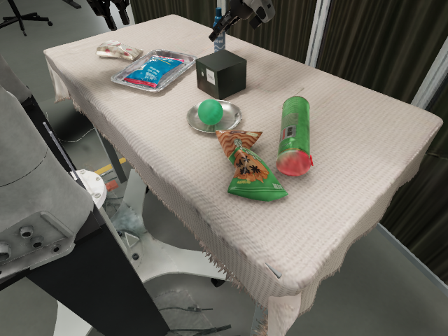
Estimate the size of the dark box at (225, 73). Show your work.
Actual span ≈ 14.1 cm
Edge pixels: (196, 76), (246, 72)
Apparent span = √((246 - 196)² + (76 - 72)²) = 50 px
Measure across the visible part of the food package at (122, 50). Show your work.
Actual span ≈ 14.4 cm
Edge pixels: (98, 46), (140, 53)
Apparent span = √((140 - 98)² + (53 - 46)²) = 43 px
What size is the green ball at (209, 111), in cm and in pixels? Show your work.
Actual span ≈ 6.0 cm
Edge pixels: (201, 121), (219, 102)
Apparent span = √((219 - 201)² + (121 - 102)²) = 26 px
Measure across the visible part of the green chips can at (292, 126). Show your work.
Actual span ≈ 6.2 cm
Edge pixels: (280, 126), (310, 127)
Apparent span = √((310 - 280)² + (127 - 126)²) = 30 px
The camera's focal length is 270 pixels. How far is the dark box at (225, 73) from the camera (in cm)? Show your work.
Depth = focal length × actual span / apparent span = 270 × 14.1 / 50 = 76.1 cm
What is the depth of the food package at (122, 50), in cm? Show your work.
Depth = focal length × actual span / apparent span = 270 × 14.4 / 43 = 90.4 cm
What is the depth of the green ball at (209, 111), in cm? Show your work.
Depth = focal length × actual span / apparent span = 270 × 6.0 / 26 = 62.3 cm
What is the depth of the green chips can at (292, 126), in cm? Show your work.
Depth = focal length × actual span / apparent span = 270 × 6.2 / 30 = 55.8 cm
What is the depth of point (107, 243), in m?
0.515
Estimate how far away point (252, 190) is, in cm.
50.0
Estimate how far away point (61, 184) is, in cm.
42.1
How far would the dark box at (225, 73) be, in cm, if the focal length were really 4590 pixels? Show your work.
Depth = focal length × actual span / apparent span = 4590 × 14.1 / 50 = 1294.4 cm
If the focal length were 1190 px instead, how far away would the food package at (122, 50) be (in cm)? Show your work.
Depth = focal length × actual span / apparent span = 1190 × 14.4 / 43 = 398.5 cm
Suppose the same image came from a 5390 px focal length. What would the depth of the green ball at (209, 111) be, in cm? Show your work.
Depth = focal length × actual span / apparent span = 5390 × 6.0 / 26 = 1243.8 cm
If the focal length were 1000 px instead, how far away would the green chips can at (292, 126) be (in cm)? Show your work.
Depth = focal length × actual span / apparent span = 1000 × 6.2 / 30 = 206.7 cm
